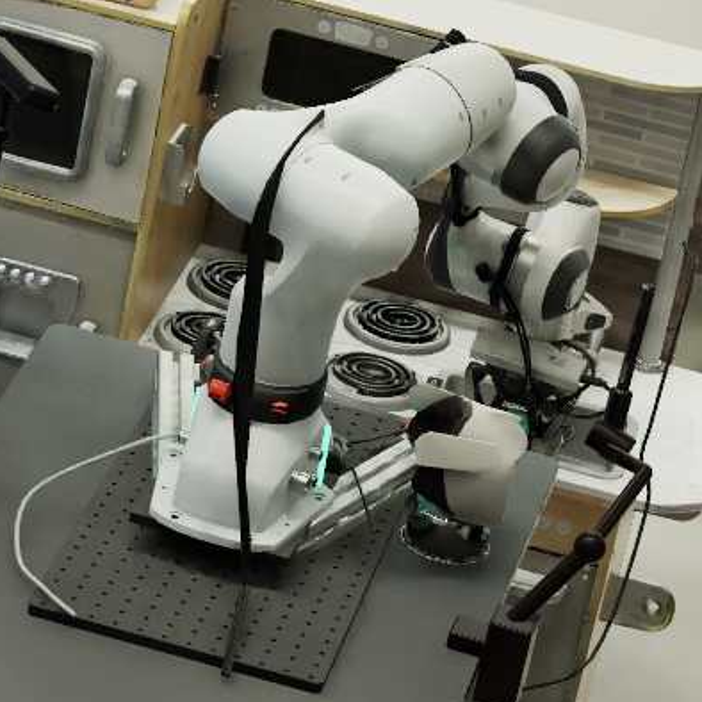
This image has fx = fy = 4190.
Operator: How far away from the viewer does the surface at <100, 528> sit? Tell me briefly.
Robot: That's 4.32 meters.
Operator: please estimate depth for the off-white rounded shell located at <473, 494>
Tell me briefly.
Robot: Looks like 4.33 meters.
Operator: What's the camera depth reading for the surface at <626, 237>? Tell me briefly.
Robot: It's roughly 5.19 meters from the lens.
